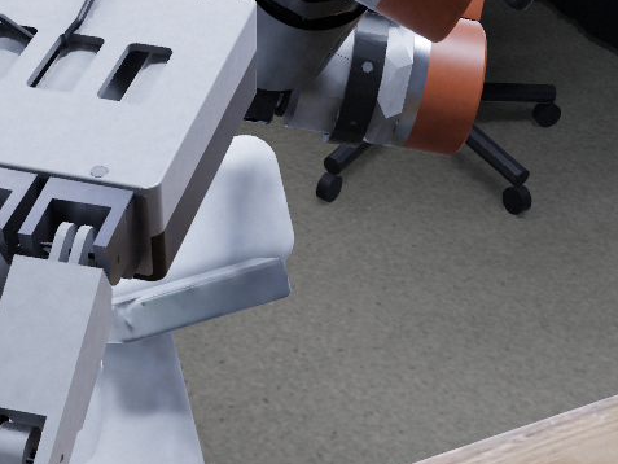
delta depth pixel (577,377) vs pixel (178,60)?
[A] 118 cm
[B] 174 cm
[B]
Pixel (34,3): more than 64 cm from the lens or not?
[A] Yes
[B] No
[B]
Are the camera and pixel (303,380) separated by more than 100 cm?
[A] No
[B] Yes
[B]
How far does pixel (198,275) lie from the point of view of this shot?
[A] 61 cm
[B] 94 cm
[B]
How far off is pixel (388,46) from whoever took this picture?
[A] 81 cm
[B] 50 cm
[A]
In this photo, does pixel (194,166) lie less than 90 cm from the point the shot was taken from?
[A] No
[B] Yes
[B]
